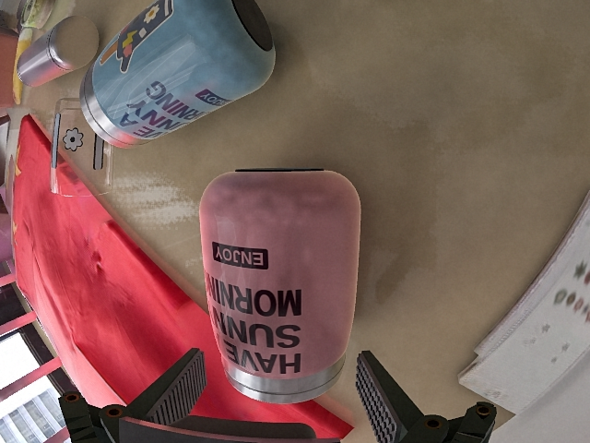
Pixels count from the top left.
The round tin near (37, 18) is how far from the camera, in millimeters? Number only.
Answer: 262
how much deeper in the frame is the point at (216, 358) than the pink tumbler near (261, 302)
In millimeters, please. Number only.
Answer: 105
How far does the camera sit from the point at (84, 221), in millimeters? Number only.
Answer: 264
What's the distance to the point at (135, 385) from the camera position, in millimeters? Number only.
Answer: 264
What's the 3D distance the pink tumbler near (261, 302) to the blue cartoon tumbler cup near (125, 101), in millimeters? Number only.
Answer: 132
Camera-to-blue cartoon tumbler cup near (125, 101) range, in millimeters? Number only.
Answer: 136
